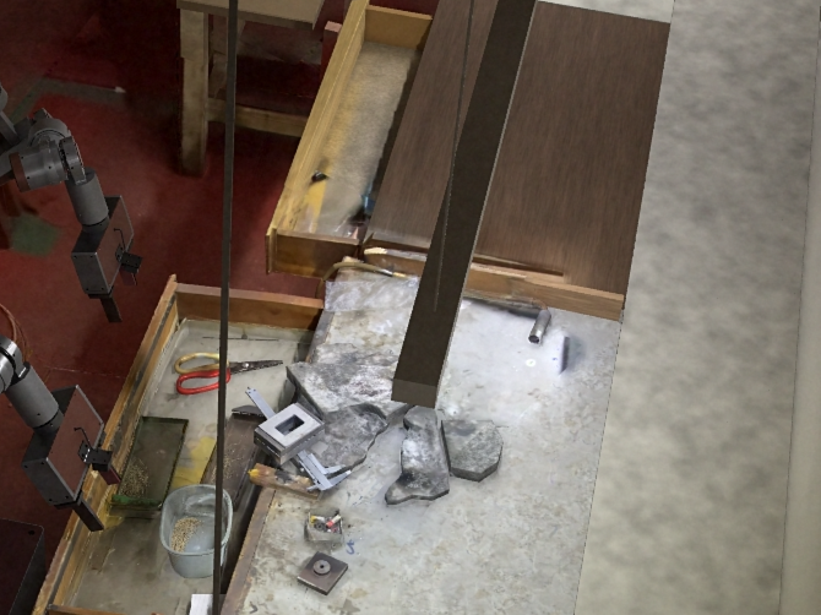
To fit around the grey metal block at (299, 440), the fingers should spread 0.3 ft.
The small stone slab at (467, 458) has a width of 0.3 ft.
